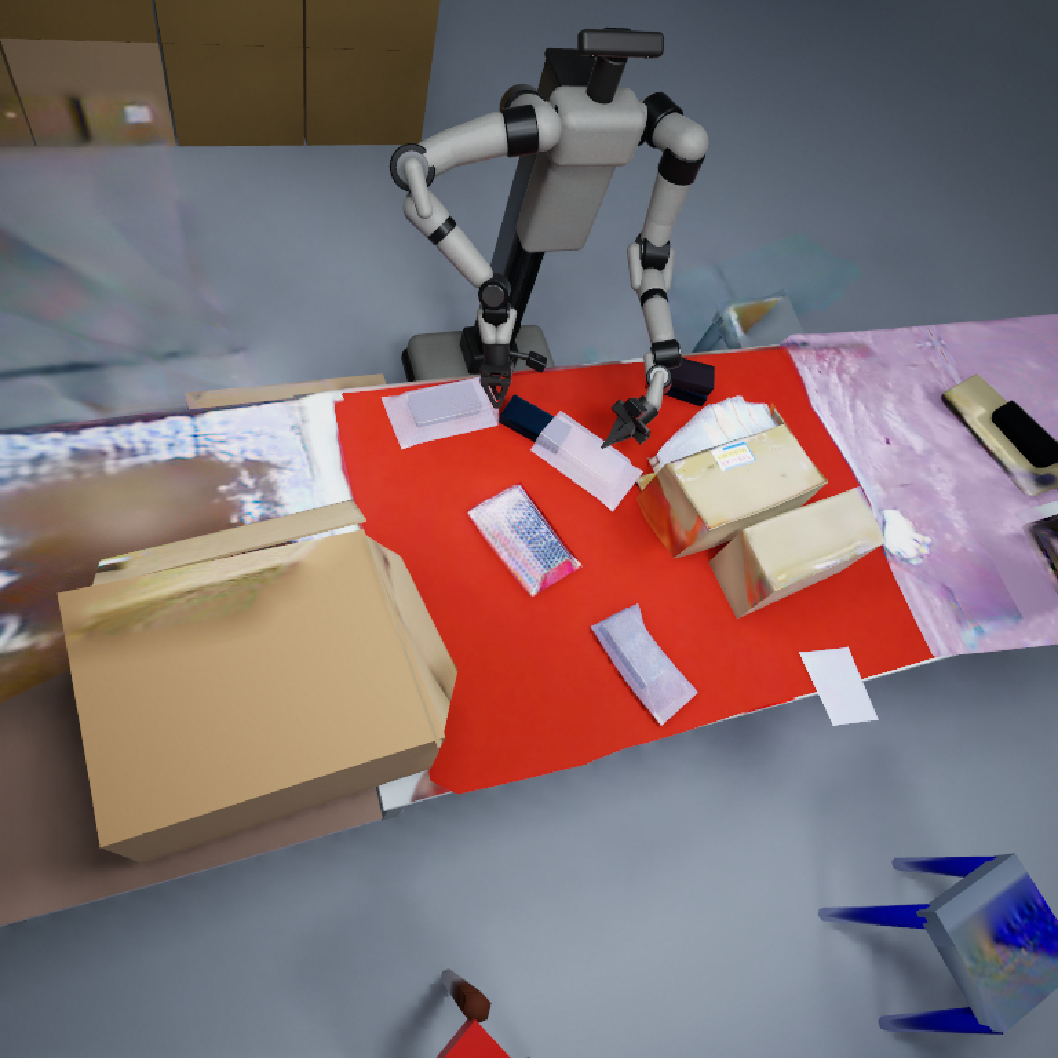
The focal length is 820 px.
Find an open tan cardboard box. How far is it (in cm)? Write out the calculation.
Position in the image: (773, 485)
Opposite edges: (651, 528), (801, 447)
Apparent size = √((801 - 651)² + (528 - 447)²) = 170 px
Physical size ≈ 38.1 cm
Depth = focal length × physical size / apparent size = 820 × 38.1 / 170 = 183.8 cm
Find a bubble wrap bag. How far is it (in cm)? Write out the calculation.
Position in the image: (602, 480)
Opposite edges: (544, 428), (628, 490)
Apparent size = √((628 - 544)² + (490 - 428)²) = 104 px
Physical size ≈ 23.8 cm
Depth = focal length × physical size / apparent size = 820 × 23.8 / 104 = 187.7 cm
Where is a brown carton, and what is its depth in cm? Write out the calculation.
Position in the image: (323, 628)
Opposite edges: (80, 722), (439, 632)
Apparent size = √((439 - 80)² + (722 - 632)²) = 370 px
Physical size ≈ 56.6 cm
Depth = focal length × physical size / apparent size = 820 × 56.6 / 370 = 125.4 cm
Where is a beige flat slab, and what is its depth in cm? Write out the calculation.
Position in the image: (970, 402)
Opposite edges: (959, 384), (1052, 489)
Apparent size = √((1052 - 959)² + (489 - 384)²) = 140 px
Physical size ≈ 36.9 cm
Depth = focal length × physical size / apparent size = 820 × 36.9 / 140 = 216.1 cm
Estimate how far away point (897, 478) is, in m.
2.099
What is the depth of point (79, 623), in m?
1.226
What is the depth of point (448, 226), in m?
1.632
